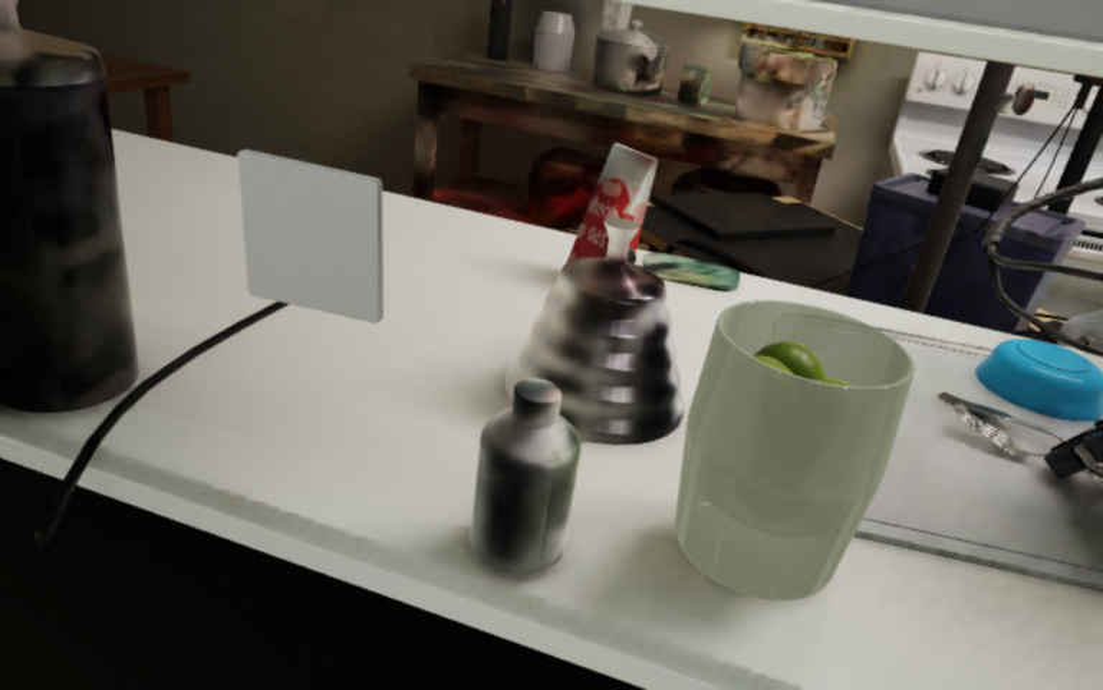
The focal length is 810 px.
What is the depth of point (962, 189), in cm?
113.9
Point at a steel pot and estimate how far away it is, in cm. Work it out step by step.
Pixel: (631, 49)
Opposite edges: (627, 94), (636, 20)
Size in pixels = √((636 − 627)² + (94 − 20)²) = 75 px
Actual size ≈ 21.8 cm
Depth = focal length × actual size ÷ size in pixels = 810 × 21.8 ÷ 75 = 235.4 cm
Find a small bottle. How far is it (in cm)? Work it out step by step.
Pixel: (533, 534)
Opposite edges: (509, 573), (541, 379)
Size in pixels = √((541 − 509)² + (573 − 379)²) = 197 px
Actual size ≈ 11.9 cm
Depth = focal length × actual size ÷ size in pixels = 810 × 11.9 ÷ 197 = 48.9 cm
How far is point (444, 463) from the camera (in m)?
0.580
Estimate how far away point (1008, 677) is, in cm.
46.4
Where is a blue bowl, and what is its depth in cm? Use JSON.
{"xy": [1041, 371], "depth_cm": 76.4}
